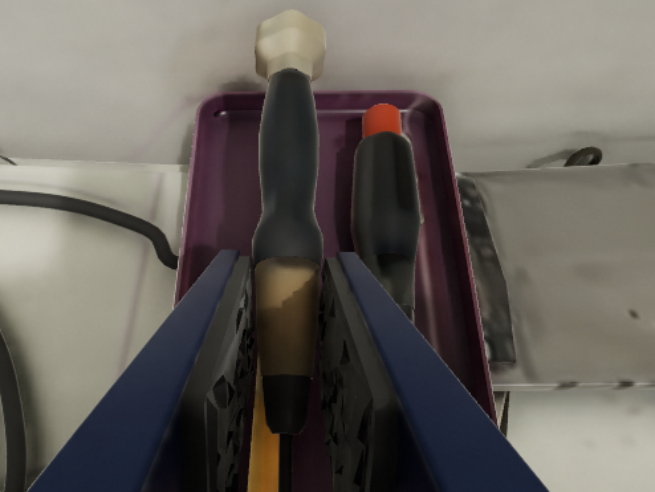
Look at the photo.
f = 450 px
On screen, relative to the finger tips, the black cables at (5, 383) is lower.
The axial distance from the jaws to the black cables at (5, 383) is 2.2 cm.
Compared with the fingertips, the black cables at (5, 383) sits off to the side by 7.4 cm to the left.
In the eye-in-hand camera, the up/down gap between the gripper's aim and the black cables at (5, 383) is 2.8 cm down.
